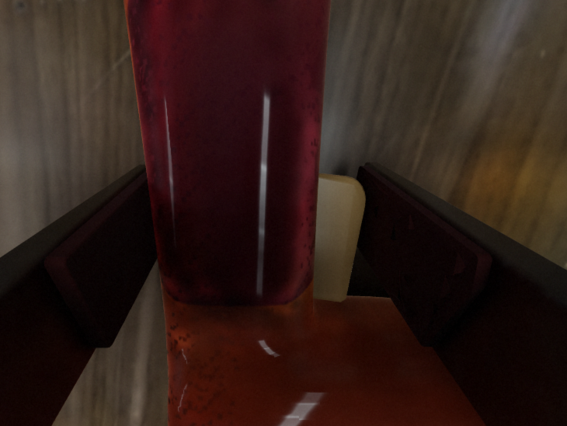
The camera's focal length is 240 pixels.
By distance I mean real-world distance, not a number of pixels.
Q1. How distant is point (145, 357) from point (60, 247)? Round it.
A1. about 11 centimeters

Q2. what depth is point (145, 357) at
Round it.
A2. about 10 centimeters

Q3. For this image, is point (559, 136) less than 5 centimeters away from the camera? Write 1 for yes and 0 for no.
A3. 0

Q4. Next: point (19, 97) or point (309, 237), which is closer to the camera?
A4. point (309, 237)

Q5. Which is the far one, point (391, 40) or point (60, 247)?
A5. point (391, 40)

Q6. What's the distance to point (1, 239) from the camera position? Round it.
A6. about 9 centimeters

